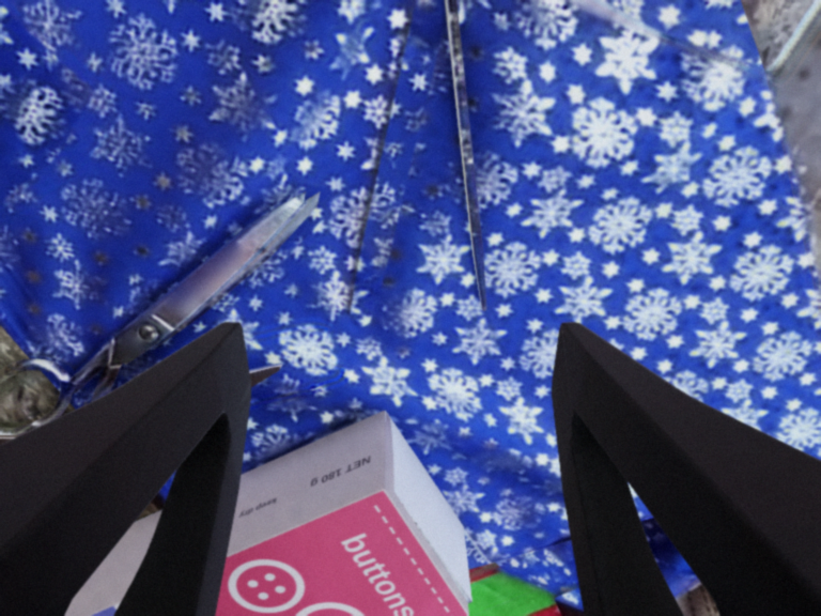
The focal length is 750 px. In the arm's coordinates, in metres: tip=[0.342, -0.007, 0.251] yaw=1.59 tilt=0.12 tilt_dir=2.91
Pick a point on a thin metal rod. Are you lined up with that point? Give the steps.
Thin metal rod: at (466, 140)
Spot straight below the gripper: (390, 87)
Offset right in the picture ≈ 0.030 m
Offset up in the picture ≈ -0.021 m
Picture right, in the arm's axes = (cos(yaw), sin(yaw)) = (cos(1.59), sin(1.59)) = (-0.019, 1.000)
Picture up, in the arm's axes = (-sin(yaw), cos(yaw)) = (-1.000, -0.019)
Move = offset right × picture right + offset up × picture up = 0.030 × (-0.019, 1.000) + (-0.021) × (-1.000, -0.019) = (0.020, 0.030) m
Target = tip + move = (0.342, -0.007) + (0.020, 0.030) = (0.362, 0.023) m
Length of the move = √(0.020² + 0.030²) = 0.036 m
Lined up (within 0.02 m)? 0.036 ≥ 0.02, so no
